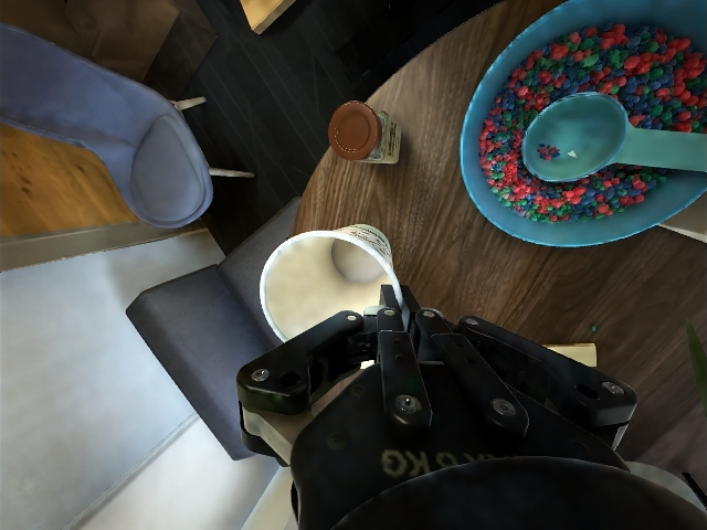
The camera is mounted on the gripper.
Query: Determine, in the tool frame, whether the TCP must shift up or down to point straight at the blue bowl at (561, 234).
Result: up
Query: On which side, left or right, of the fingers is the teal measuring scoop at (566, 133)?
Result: right
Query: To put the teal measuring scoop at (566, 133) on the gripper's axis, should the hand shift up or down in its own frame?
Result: up
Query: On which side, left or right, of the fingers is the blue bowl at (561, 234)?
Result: right
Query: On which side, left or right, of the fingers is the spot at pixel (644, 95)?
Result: right
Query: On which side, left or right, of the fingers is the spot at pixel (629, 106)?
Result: right
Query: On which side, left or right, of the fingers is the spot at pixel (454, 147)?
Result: right
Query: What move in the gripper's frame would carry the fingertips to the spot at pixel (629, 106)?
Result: 0.181 metres right, 0.126 metres up and 0.066 metres forward
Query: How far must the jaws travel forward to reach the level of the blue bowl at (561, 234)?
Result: 0.069 metres
